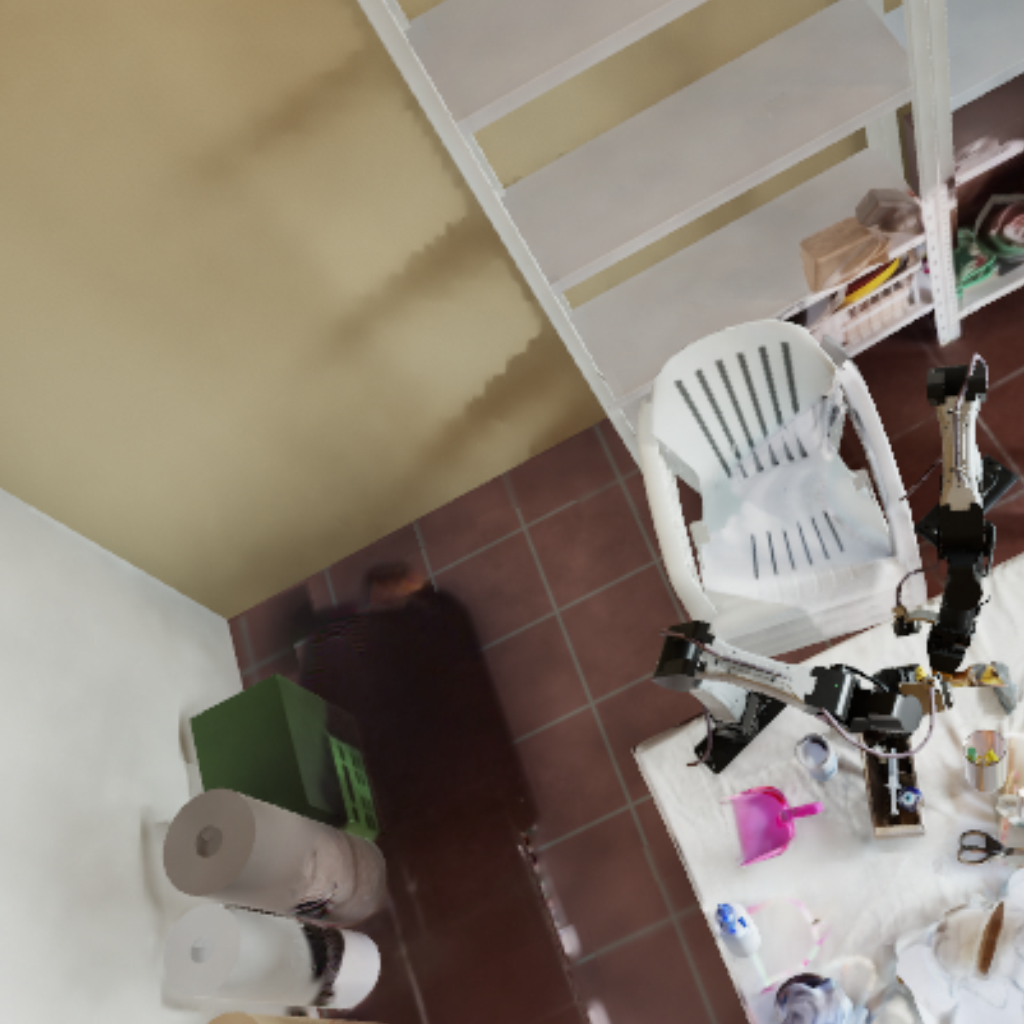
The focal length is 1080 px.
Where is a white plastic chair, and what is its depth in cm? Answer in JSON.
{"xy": [711, 422], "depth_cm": 239.4}
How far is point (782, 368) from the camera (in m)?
2.305
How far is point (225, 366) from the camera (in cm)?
266.8
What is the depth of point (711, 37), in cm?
240.9
